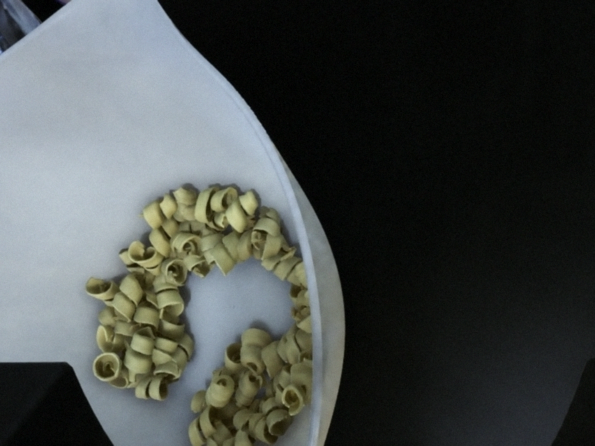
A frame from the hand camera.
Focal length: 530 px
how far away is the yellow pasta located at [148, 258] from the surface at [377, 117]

7.6 in.

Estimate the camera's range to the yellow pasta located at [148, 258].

15.3 in.

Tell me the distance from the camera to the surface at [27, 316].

14.1 in.

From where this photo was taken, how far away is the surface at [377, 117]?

13.4 in.

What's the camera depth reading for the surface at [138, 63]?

10.3 in.

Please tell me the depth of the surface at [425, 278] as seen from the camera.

12.7 in.

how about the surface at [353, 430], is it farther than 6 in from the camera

Yes.

